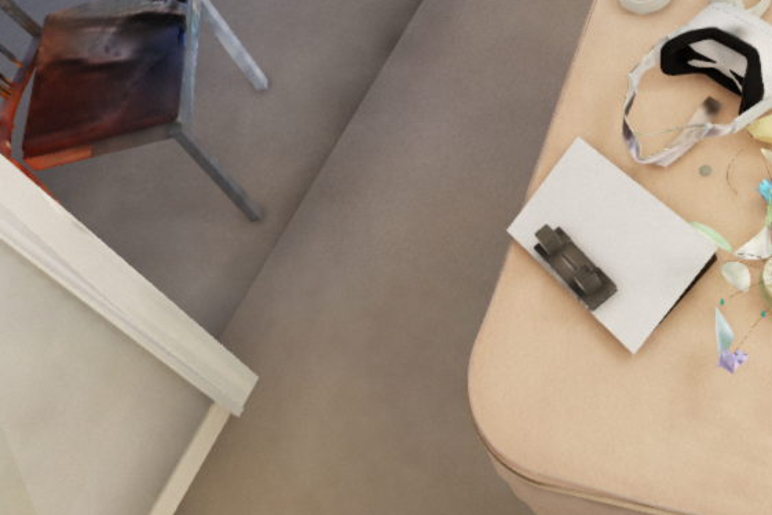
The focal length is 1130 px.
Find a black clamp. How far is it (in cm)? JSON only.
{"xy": [573, 274], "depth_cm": 155.1}
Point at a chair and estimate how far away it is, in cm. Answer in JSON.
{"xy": [165, 62], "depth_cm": 256.4}
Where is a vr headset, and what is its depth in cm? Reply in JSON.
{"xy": [747, 62], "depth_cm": 159.2}
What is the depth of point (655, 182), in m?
1.658
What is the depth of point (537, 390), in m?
1.571
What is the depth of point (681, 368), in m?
1.521
